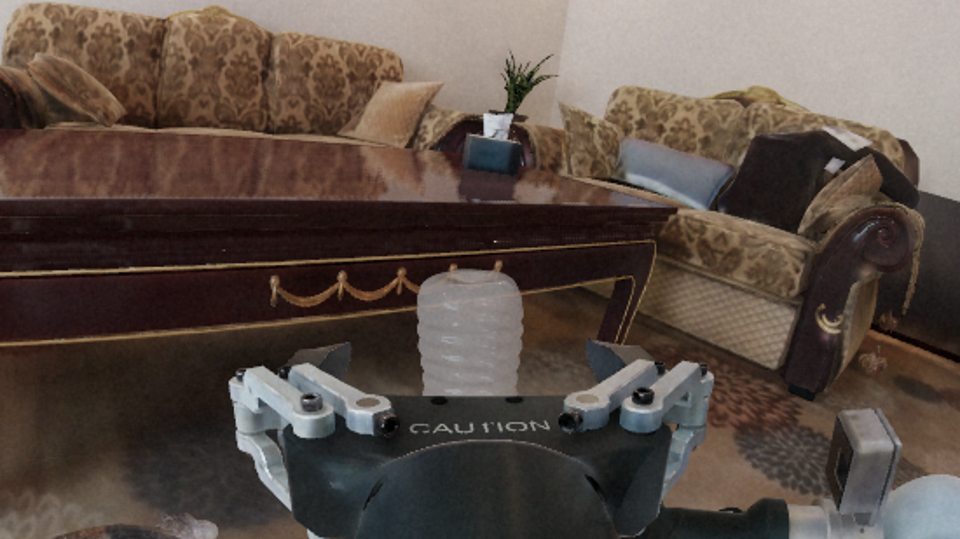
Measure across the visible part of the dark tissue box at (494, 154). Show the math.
True size: about 15.1 cm
Opposite edges: (464, 150), (519, 159)
Size in the image = sqrt((519 - 464)^2 + (159 - 150)^2) = 56 px
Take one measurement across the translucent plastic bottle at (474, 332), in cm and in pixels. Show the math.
True size: about 5.4 cm
Opposite edges: (417, 332), (523, 332)
Size in the image = 523 - 417 = 106 px
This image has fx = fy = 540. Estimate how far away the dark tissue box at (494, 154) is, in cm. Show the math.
Depth = focal length * true size / size in the image = 540 * 15.1 / 56 = 145.6 cm
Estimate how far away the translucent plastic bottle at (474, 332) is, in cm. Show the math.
Depth = focal length * true size / size in the image = 540 * 5.4 / 106 = 27.5 cm
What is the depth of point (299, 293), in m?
0.778
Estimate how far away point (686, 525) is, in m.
0.238
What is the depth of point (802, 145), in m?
1.635
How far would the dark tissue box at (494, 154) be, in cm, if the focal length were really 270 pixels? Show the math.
Depth = focal length * true size / size in the image = 270 * 15.1 / 56 = 72.8 cm
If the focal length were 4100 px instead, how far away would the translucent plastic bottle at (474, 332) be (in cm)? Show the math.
Depth = focal length * true size / size in the image = 4100 * 5.4 / 106 = 208.9 cm
